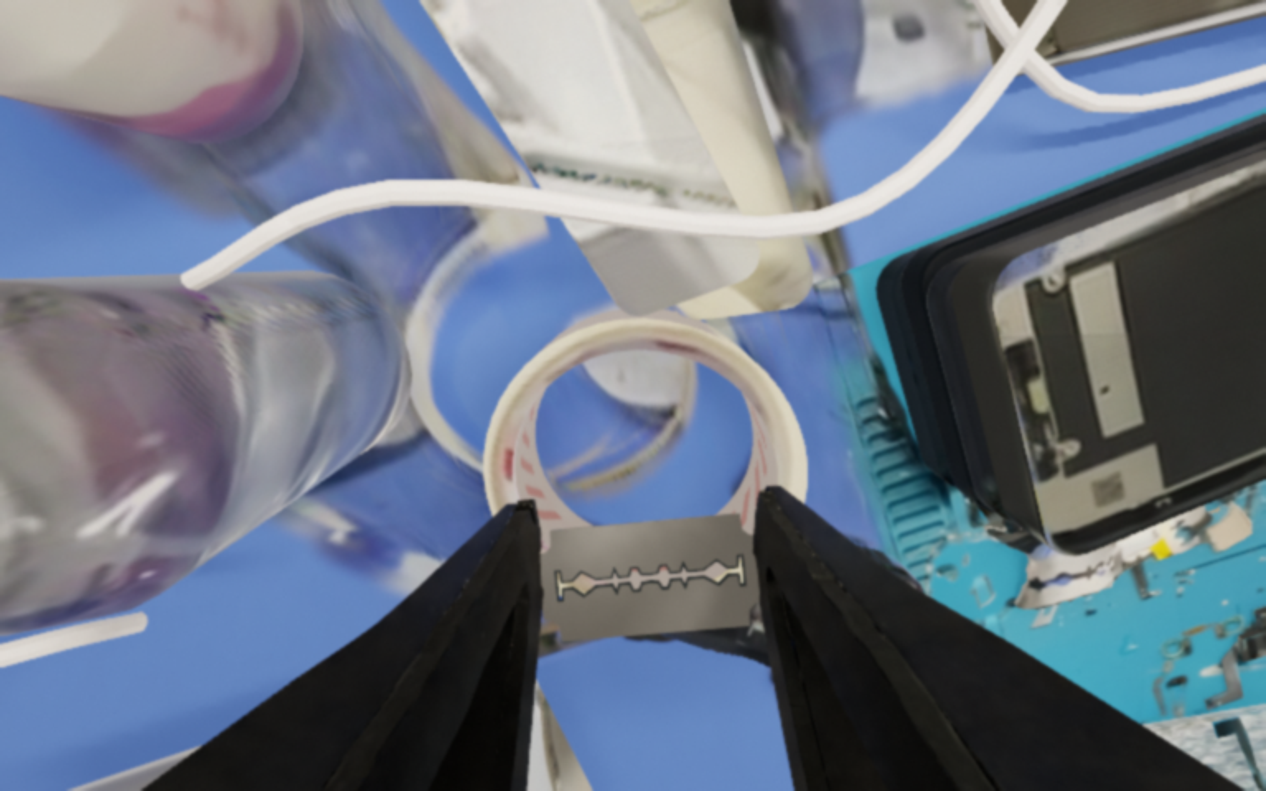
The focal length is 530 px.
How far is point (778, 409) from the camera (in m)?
0.139
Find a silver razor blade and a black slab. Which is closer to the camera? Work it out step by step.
Silver razor blade: at (712, 536), depth ≈ 9.7 cm
Black slab: at (889, 272), depth ≈ 15.5 cm
Depths: 9.7 < 15.5
Closer: silver razor blade
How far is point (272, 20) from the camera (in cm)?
13.3
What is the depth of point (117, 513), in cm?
7.9
